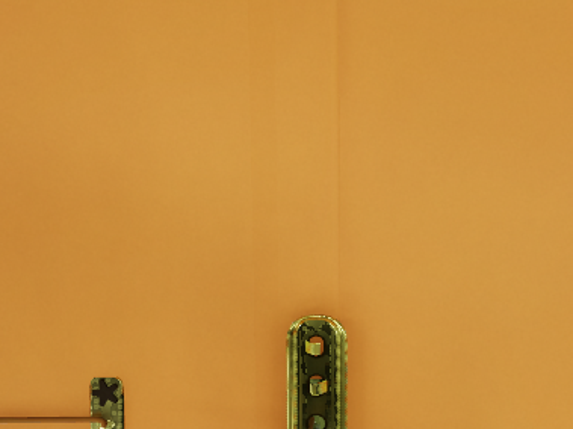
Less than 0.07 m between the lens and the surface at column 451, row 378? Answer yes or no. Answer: no
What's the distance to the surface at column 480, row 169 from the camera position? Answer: 0.097 m
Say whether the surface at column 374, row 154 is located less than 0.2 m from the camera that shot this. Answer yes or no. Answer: yes
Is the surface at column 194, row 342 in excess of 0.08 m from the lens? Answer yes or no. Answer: yes
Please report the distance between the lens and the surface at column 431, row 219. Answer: 0.099 m
